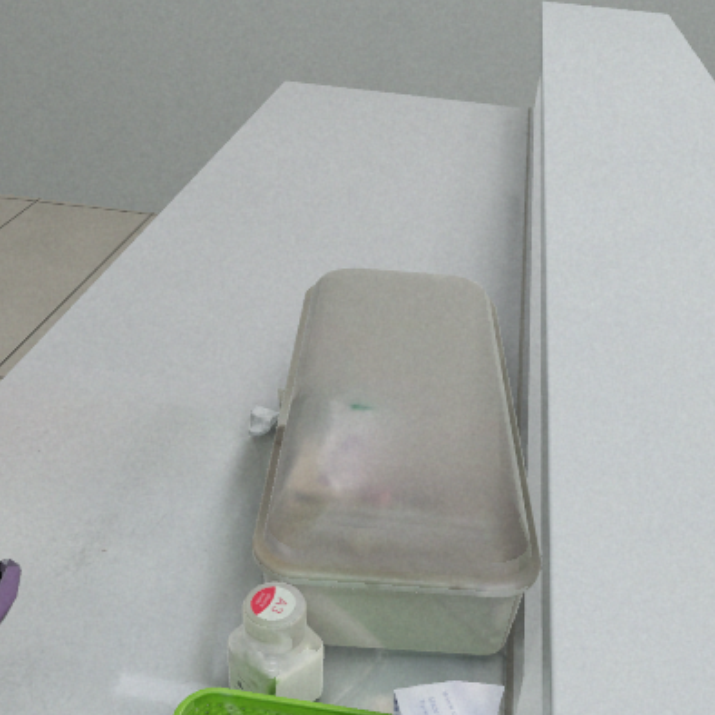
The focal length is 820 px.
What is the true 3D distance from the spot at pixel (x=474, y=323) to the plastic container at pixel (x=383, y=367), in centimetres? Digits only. 9.2
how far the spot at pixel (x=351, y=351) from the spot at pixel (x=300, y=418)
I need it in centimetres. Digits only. 7.2
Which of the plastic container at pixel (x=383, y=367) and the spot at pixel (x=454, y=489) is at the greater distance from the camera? plastic container at pixel (x=383, y=367)
